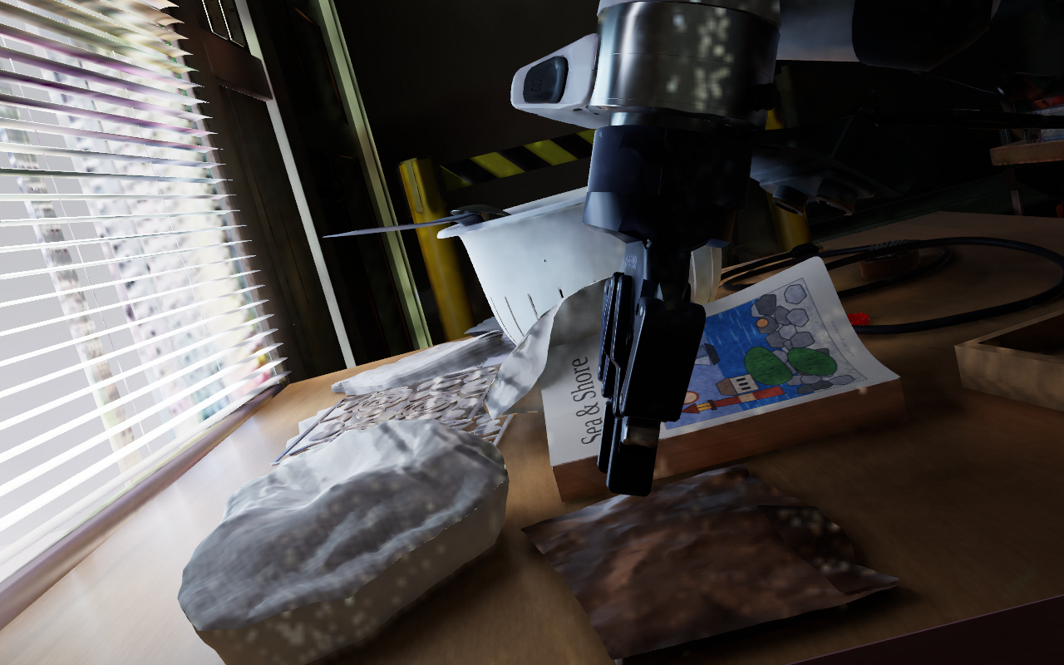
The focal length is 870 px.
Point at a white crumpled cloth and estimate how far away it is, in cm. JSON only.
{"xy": [334, 531], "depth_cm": 41.5}
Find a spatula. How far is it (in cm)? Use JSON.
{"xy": [465, 218], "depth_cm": 69.2}
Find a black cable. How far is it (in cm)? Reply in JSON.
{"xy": [797, 252], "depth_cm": 106.7}
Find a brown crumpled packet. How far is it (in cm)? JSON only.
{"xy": [717, 591], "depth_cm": 33.3}
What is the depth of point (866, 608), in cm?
31.0
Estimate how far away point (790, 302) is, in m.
0.56
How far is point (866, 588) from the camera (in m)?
0.31
